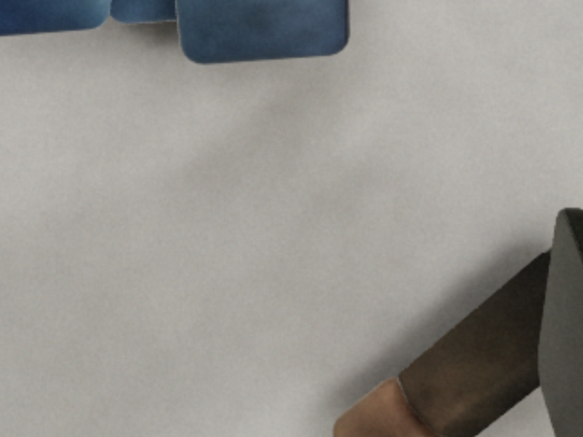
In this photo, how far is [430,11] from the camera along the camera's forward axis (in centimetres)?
22.3

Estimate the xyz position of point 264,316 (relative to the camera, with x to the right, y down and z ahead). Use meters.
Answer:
(-0.004, 0.016, 0.250)

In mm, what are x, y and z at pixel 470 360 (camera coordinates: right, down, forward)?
(27, 21, 238)

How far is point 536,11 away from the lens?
22.3cm

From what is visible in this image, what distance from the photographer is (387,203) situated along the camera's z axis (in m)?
0.24

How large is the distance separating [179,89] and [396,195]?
1.48 inches

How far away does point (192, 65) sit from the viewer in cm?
22.6

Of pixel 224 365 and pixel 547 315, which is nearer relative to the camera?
pixel 547 315

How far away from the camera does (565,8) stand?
22.2 cm

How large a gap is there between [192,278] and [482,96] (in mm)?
53

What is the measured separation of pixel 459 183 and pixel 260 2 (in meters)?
0.06

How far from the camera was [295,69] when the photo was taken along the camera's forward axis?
22.7 centimetres

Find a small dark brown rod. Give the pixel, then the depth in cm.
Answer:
(407, 430), 24.2 cm

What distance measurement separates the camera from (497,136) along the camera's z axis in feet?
0.77

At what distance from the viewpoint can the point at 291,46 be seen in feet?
0.66

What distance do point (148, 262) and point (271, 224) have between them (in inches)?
0.80
